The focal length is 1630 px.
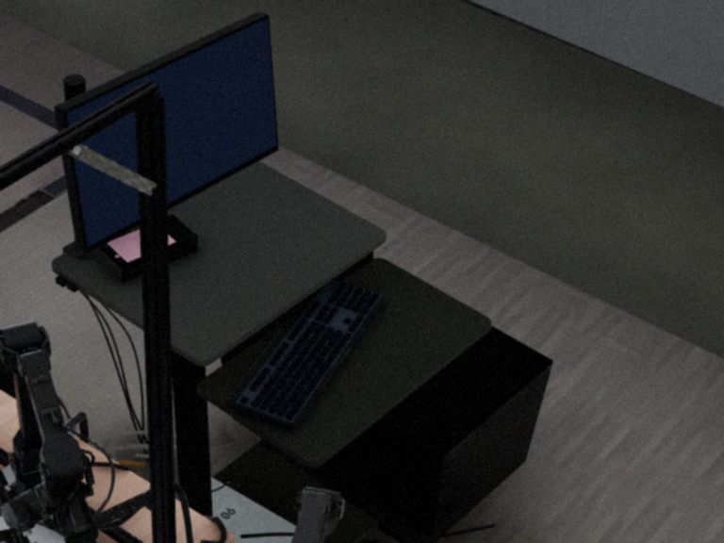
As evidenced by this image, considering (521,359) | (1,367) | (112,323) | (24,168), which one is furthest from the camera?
(112,323)

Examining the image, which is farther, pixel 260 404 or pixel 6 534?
pixel 260 404

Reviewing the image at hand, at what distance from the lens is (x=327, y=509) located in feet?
9.192

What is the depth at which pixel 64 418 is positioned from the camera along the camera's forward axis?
14.188 ft

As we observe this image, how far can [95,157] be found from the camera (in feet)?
7.113

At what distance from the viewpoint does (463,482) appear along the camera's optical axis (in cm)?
400.1

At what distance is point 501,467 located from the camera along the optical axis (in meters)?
4.160

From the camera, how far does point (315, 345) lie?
3312mm

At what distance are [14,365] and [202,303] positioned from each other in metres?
0.614

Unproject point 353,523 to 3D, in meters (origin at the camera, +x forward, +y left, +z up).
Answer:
(3.976, 0.022, -0.617)

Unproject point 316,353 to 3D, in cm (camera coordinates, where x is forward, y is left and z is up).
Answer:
(329.4, 9.3, -16.5)

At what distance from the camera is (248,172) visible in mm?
3679

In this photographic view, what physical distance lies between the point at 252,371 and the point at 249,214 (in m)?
0.451

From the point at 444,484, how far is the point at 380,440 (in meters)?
0.188

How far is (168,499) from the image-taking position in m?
2.713

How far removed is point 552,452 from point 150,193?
2.258 m

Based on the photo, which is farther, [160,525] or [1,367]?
[1,367]
